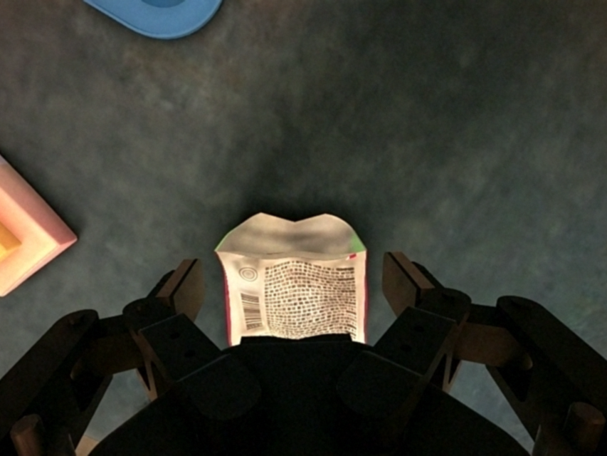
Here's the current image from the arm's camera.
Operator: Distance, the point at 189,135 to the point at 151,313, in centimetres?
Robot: About 12.2 centimetres
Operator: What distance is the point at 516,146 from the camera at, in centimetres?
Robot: About 20.4 centimetres
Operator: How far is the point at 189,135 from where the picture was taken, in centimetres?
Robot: About 18.3 centimetres
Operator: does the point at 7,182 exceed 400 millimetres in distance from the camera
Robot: No
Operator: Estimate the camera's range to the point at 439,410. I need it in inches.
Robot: About 2.6 inches
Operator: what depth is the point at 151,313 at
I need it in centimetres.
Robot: About 9.6 centimetres
